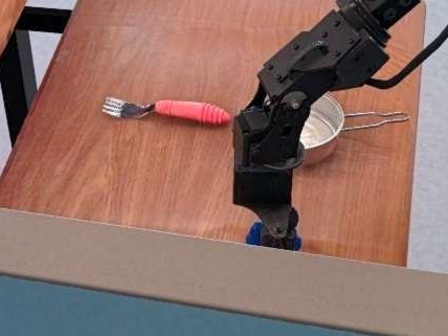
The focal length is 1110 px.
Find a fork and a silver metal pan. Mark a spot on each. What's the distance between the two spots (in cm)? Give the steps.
Fork: at (214, 113), depth ~ 114.6 cm
Silver metal pan: at (319, 118), depth ~ 114.7 cm
Difference in the image plane ~ 11.0 cm
Depth difference = 114.7 - 114.6 = 0.1 cm
Total distance = sqrt(difference in the image plane**2 + depth difference**2) = sqrt(11.0**2 + 0.1**2) = 11.0 cm
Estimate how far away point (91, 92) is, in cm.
120.3
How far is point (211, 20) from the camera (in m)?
1.286
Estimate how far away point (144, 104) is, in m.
1.183
